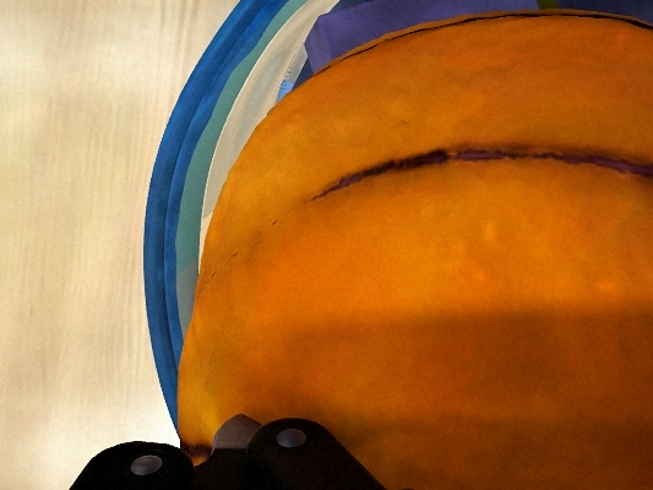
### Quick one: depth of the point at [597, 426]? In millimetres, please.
107 mm

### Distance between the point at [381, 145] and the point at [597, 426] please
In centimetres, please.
5.3 cm

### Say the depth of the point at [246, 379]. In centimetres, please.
13.0 cm

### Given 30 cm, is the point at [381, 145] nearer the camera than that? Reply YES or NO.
YES

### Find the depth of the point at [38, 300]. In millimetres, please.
510 mm

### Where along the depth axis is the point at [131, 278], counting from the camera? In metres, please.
0.507 m

